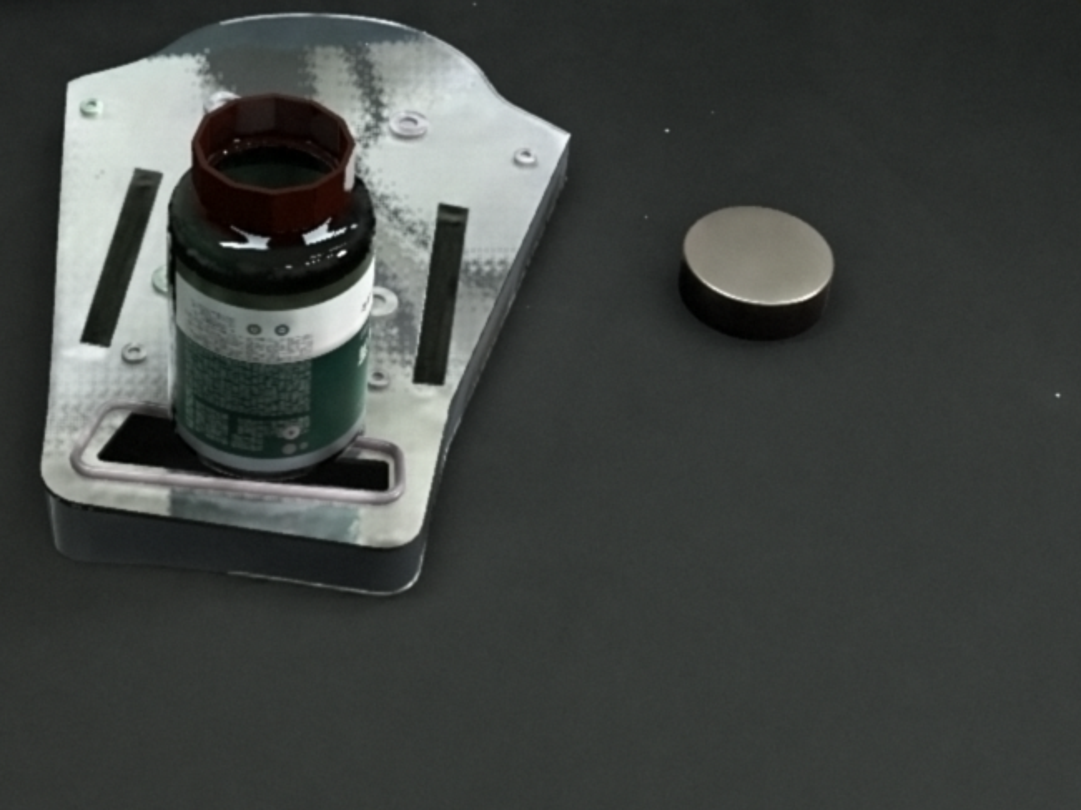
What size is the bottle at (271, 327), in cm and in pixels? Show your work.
True size: about 12.2 cm
Edges: (271, 93), (271, 480)
Apparent size = 480 - 93 = 387 px
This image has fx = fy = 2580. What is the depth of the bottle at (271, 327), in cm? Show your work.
Depth = focal length * true size / apparent size = 2580 * 12.2 / 387 = 81.3 cm
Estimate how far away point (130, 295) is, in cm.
87.9
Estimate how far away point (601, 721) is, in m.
0.78
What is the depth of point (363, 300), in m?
0.79
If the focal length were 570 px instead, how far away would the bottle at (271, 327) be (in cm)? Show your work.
Depth = focal length * true size / apparent size = 570 * 12.2 / 387 = 18.0 cm
